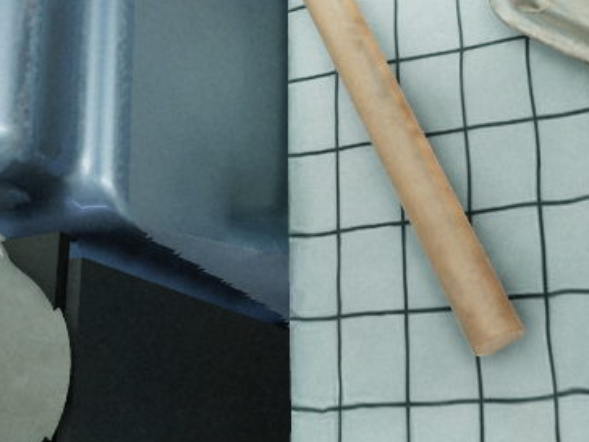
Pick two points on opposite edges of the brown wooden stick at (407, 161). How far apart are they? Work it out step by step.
Actual size ~ 2.8 cm
Edge pixels: (385, 173), (431, 149)
Size in the image = sqrt((431 - 385)**2 + (173 - 149)**2) = 52 px
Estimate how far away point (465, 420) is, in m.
0.55
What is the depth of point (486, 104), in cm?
60.5
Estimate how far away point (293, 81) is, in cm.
66.6
